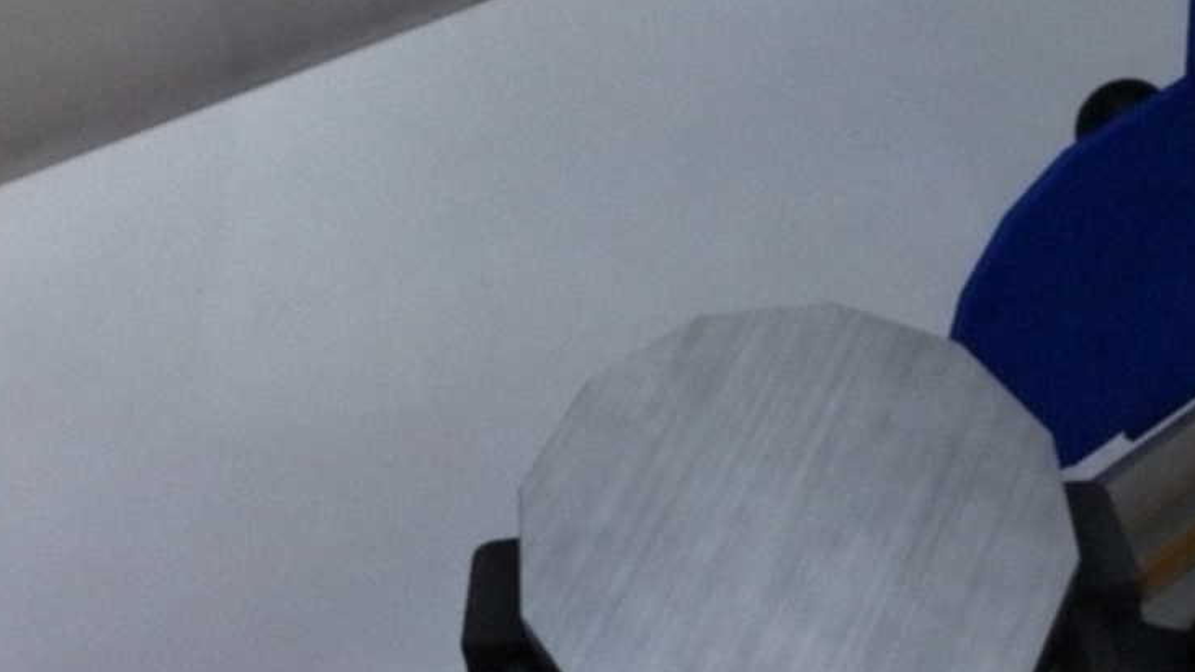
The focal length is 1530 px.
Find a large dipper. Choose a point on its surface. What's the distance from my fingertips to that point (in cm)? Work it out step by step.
Where the fingertips would meet: at (793, 584), depth ≈ 18.1 cm
Large dipper: at (692, 605), depth ≈ 15.6 cm
Ahead = object depth − fingertip depth = 15.6 − 18.1 = -2.5 cm
Right of the fingertips ≈ -1.2 cm
Down from the fingertips ≈ 0.1 cm
Total distance = √(ahead² + right² + down²) = √((-2.5)² + (-1.2)² + 0.1²) = 2.8 cm
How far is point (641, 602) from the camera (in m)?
0.16
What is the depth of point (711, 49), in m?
0.60
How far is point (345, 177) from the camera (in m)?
0.57
